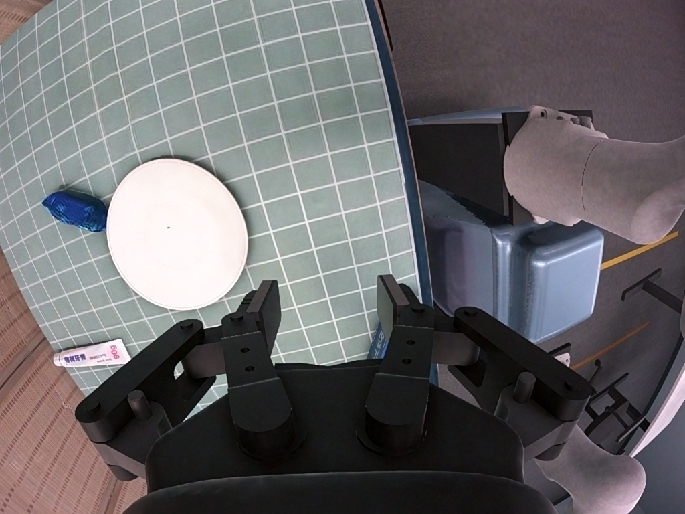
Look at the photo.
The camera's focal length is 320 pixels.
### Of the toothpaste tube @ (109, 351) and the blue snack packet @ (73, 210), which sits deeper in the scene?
I'd go with the toothpaste tube.

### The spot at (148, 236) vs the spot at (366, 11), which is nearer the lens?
The closer one is the spot at (366, 11).

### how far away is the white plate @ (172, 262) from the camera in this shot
Around 39.4 cm.

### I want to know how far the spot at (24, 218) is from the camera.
It's roughly 32.5 cm from the lens.

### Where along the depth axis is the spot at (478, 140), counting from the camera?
The spot at (478, 140) sits about 45.3 cm away.

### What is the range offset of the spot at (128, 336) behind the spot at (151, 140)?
9.3 cm farther.

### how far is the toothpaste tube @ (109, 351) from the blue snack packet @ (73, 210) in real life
It's about 25.2 cm.

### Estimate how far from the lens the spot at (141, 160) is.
Close to 34.0 cm.

